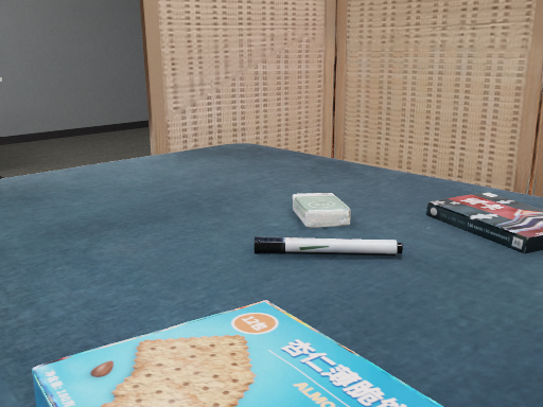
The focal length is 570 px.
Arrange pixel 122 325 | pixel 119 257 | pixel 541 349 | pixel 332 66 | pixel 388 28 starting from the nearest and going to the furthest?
pixel 541 349 → pixel 122 325 → pixel 119 257 → pixel 388 28 → pixel 332 66

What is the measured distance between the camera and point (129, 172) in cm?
93.2

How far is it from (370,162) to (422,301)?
924mm

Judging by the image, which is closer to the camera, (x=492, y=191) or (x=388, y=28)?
(x=492, y=191)

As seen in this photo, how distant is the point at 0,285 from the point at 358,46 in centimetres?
103.0

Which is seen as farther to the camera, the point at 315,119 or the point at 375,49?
the point at 315,119

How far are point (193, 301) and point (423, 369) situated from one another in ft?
0.627

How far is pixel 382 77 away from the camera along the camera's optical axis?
1.289 metres

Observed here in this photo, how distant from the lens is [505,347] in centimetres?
38.5

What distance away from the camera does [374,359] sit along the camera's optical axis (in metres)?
0.373

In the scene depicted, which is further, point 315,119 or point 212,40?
point 315,119

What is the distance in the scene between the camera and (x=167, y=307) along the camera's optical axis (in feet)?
1.480

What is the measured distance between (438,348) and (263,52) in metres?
0.965

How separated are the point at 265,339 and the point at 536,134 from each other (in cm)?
93.3

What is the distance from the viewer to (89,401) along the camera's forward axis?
0.245 metres

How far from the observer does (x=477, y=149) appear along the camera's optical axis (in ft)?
3.792

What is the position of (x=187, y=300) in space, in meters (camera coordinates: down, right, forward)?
(0.079, -0.069, 0.464)

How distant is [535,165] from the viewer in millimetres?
1072

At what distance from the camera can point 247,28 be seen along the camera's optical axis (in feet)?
3.935

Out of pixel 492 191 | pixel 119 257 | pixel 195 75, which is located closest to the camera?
pixel 119 257

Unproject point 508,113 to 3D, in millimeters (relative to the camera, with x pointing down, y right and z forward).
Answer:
(-174, 460, 1098)

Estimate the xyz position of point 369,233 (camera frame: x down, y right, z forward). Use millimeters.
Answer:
(33, 107, 616)

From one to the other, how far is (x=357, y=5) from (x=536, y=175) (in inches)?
21.72
